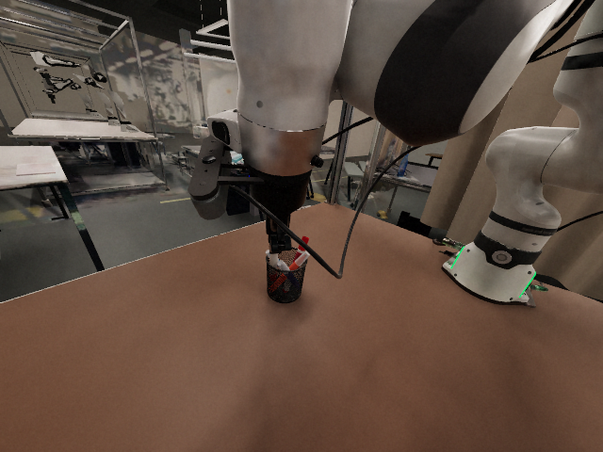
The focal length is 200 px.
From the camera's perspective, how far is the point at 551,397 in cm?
32.7

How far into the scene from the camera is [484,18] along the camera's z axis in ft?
0.343

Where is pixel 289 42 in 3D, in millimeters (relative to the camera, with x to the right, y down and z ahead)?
(-7, -115, 126)

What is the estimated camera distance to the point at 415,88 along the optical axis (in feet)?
0.419

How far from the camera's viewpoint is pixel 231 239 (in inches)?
25.66

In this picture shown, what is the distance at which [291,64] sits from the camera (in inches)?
5.28

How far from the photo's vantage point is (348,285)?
1.683 ft

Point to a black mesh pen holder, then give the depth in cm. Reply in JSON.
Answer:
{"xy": [272, 296], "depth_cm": 45.6}

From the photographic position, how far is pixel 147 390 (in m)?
0.285

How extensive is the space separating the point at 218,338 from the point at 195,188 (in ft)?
0.973

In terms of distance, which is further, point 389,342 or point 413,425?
point 389,342

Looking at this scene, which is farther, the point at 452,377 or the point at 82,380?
the point at 452,377

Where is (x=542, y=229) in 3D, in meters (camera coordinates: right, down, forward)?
(0.508, 0.007, 0.422)

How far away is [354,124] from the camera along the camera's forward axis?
0.280 metres

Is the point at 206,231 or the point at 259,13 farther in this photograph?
the point at 206,231

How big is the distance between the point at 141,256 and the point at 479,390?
2.077 metres

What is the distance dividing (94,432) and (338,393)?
315 millimetres
